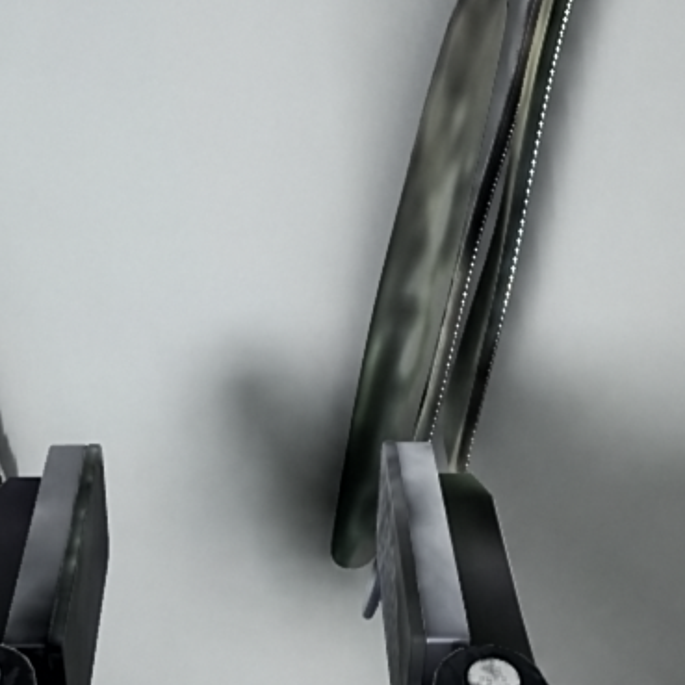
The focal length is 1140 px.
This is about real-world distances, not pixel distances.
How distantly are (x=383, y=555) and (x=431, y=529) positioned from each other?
1.7 centimetres

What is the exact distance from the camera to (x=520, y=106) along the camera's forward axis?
0.551 ft

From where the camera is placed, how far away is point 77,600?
13.0 cm

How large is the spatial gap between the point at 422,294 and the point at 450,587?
75 mm

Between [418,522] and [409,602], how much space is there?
1.3 centimetres

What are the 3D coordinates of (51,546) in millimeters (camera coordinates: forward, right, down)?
(132, -34, 24)

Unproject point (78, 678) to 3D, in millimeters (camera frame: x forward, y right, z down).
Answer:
(132, -31, 40)

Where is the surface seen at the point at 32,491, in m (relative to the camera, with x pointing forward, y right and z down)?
(0.145, -0.040, 0.019)

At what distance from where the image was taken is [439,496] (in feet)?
0.470

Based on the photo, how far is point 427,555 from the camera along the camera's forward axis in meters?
0.134

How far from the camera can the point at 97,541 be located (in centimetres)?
14.8

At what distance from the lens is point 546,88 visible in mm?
161

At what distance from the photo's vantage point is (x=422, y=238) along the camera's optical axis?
0.190 metres

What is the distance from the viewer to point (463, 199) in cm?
18.6

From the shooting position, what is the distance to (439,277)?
195mm
